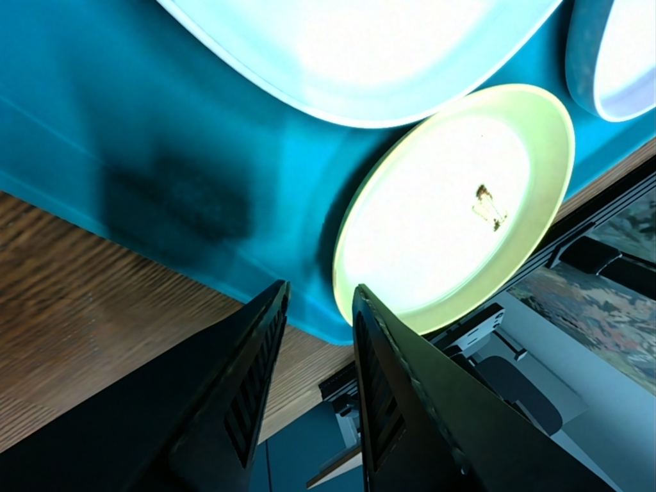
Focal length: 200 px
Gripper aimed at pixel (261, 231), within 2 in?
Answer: Yes.
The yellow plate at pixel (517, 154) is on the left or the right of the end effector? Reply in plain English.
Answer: My answer: right.
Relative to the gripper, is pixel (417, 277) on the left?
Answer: No.
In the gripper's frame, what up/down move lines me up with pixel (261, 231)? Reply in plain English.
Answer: The gripper's vertical error to pixel (261, 231), expressed in its own frame, is 0.8 in up.
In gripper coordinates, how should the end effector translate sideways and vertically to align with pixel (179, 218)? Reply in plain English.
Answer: Move 2.5 in to the left and 1.3 in up.
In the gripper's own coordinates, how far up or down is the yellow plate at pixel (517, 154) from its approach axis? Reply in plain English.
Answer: About 2.1 in up.
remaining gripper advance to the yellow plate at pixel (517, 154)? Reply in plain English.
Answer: 3.1 in or so.
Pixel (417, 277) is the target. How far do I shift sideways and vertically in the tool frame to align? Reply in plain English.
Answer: Aligning the claw with pixel (417, 277) in gripper coordinates takes 3.2 in to the right and 1.7 in down.
